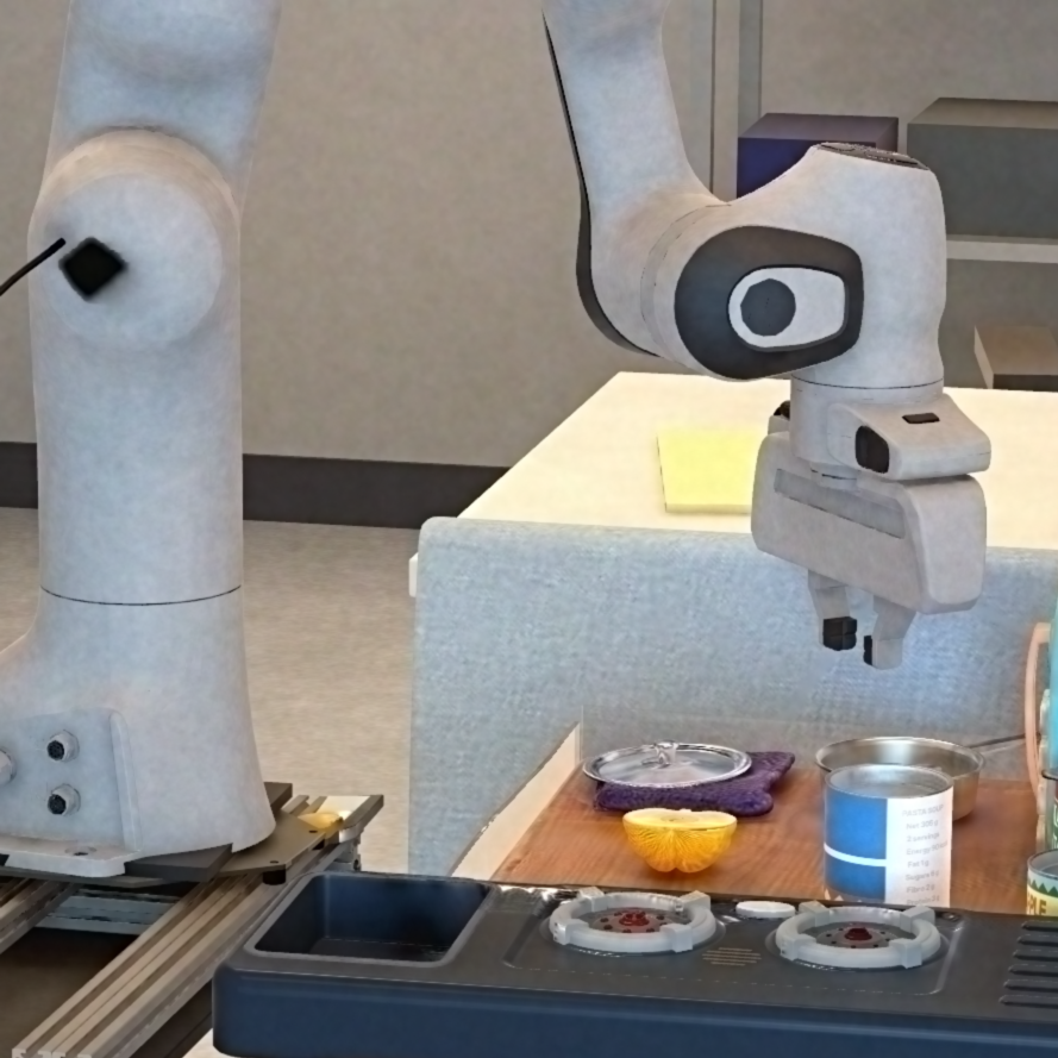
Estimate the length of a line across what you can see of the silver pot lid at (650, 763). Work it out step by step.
Actual size ≈ 9.9 cm
Edges: (584, 763), (750, 763)
Size in pixels = 750 - 584 = 166 px
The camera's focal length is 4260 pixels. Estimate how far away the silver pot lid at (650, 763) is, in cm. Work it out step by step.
Depth = focal length * actual size / size in pixels = 4260 * 9.9 / 166 = 254.1 cm
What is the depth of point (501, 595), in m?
2.655
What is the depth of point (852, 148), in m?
2.399
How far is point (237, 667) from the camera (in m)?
2.324
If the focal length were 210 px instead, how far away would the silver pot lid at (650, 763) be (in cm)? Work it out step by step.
Depth = focal length * actual size / size in pixels = 210 * 9.9 / 166 = 12.5 cm
